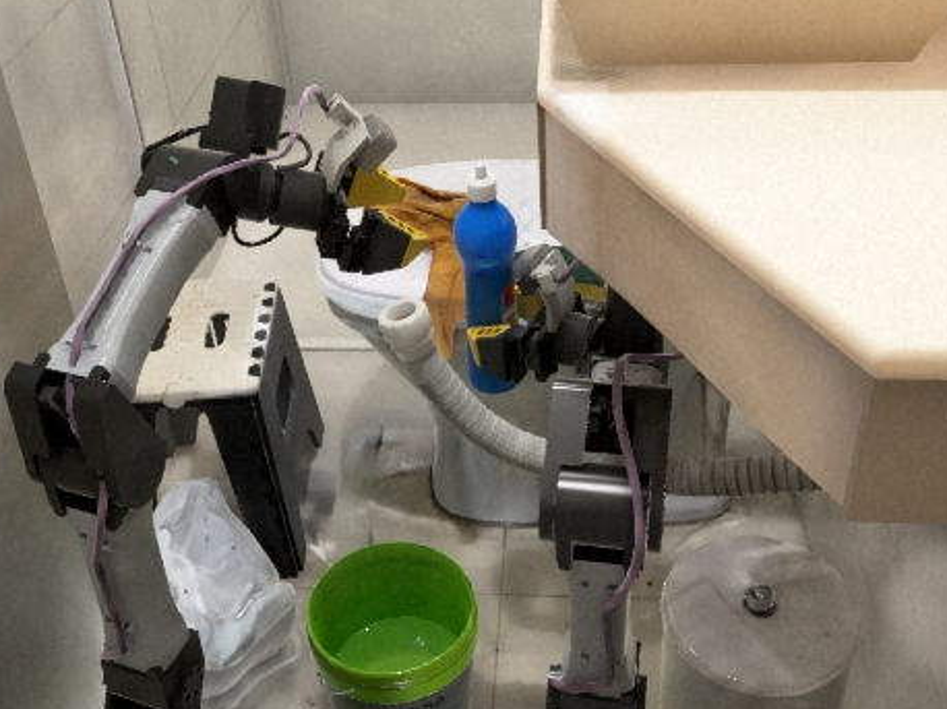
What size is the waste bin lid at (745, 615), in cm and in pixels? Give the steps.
Actual size ≈ 20.6 cm
Opposite edges: (661, 615), (859, 615)
Apparent size = 859 − 661 = 198 px
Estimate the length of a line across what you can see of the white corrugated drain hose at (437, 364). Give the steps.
Actual size ≈ 22.5 cm
Opposite edges: (386, 306), (533, 473)
Apparent size = √((533 − 386)² + (473 − 306)²) = 222 px
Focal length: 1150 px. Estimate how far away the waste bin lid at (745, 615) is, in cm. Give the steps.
Depth = focal length × actual size / apparent size = 1150 × 20.6 / 198 = 119.6 cm
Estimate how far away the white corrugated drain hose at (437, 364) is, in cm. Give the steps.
Depth = focal length × actual size / apparent size = 1150 × 22.5 / 222 = 116.6 cm
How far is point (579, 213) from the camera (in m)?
0.771
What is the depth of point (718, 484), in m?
1.059
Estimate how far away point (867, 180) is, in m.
0.631
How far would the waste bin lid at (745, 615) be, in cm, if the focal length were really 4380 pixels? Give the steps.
Depth = focal length × actual size / apparent size = 4380 × 20.6 / 198 = 455.7 cm
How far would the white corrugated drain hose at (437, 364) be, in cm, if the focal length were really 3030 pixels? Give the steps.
Depth = focal length × actual size / apparent size = 3030 × 22.5 / 222 = 307.1 cm
